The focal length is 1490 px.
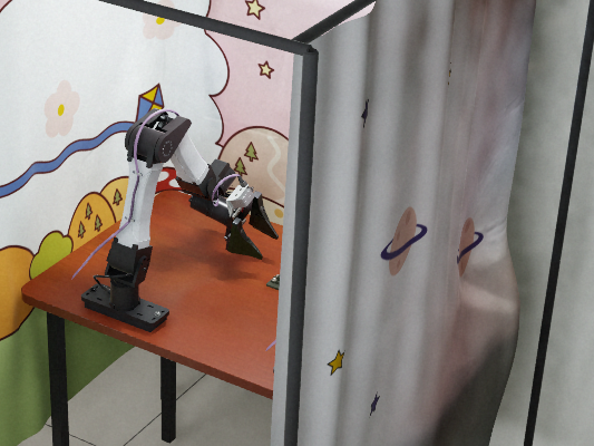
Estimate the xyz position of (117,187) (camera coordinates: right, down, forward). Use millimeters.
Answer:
(-440, -86, 3644)

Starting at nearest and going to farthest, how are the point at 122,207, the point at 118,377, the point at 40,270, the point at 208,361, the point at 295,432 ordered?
the point at 295,432
the point at 208,361
the point at 40,270
the point at 122,207
the point at 118,377

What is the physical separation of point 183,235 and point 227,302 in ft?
1.040

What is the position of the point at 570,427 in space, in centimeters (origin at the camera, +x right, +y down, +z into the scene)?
(70.5, 52.8, 385.3)

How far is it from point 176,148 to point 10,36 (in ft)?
1.411

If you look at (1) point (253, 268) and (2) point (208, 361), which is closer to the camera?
(2) point (208, 361)

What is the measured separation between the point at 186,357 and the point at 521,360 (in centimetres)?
105.7

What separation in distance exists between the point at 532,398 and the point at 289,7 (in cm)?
110.1

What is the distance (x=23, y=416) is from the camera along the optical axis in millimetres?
3539

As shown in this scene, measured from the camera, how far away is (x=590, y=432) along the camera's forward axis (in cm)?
382.6

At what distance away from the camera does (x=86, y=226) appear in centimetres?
357.0

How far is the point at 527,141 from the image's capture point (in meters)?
3.568

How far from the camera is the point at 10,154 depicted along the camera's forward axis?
10.570ft

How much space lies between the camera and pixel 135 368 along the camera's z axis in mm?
4400

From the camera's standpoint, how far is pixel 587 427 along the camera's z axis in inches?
150.54

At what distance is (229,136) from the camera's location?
3.638 meters

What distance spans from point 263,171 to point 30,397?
0.779 m

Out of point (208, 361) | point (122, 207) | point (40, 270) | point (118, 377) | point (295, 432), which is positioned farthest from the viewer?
point (118, 377)

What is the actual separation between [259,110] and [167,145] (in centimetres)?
43.5

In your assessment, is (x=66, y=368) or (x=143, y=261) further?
(x=66, y=368)

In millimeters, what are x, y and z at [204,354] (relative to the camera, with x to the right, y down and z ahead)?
(-198, 280, 3186)

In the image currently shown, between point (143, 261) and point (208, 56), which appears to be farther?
point (208, 56)

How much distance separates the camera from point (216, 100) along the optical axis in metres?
3.613
